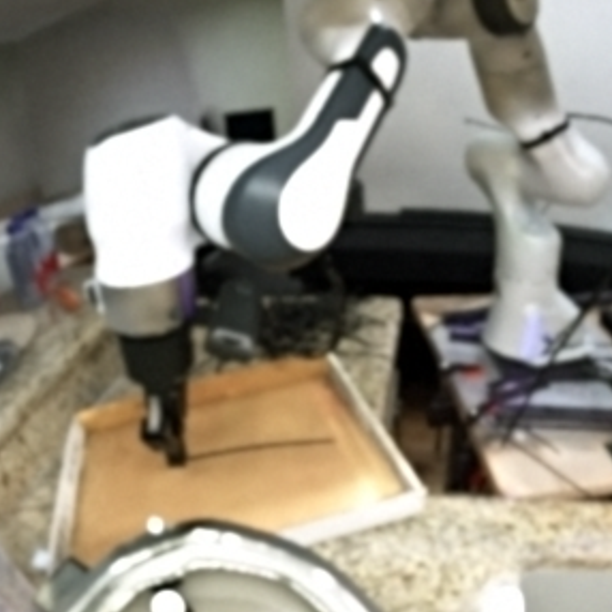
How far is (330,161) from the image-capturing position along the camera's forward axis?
14.91 inches

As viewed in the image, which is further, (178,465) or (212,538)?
(178,465)

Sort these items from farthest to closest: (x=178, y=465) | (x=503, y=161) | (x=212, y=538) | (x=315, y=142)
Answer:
(x=503, y=161) > (x=178, y=465) > (x=315, y=142) > (x=212, y=538)

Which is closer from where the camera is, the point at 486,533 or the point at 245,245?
the point at 245,245

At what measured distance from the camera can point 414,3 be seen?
0.447m

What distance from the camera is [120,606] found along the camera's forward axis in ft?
0.879

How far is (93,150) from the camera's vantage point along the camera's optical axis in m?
0.360

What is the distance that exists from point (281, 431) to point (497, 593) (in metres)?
0.355

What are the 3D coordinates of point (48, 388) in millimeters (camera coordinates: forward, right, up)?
(649, -378, -97)

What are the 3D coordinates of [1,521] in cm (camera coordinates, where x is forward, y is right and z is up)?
(52.9, -42.0, -25.2)

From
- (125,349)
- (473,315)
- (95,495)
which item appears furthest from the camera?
(473,315)

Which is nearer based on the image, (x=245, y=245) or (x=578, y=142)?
(x=245, y=245)

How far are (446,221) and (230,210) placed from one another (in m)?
1.688

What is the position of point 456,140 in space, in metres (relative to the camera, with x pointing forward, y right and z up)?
(1.928, 0.593, 0.720)

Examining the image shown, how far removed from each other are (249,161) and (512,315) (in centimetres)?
60.6

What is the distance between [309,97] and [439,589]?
6.512ft

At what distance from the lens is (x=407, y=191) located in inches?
81.34

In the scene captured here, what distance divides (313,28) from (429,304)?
862mm

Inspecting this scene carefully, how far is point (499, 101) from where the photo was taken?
2.120 ft

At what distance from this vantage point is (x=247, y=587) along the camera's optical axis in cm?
30.4

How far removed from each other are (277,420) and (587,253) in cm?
152.6

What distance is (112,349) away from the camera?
835mm

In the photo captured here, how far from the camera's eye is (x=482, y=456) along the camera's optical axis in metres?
0.694
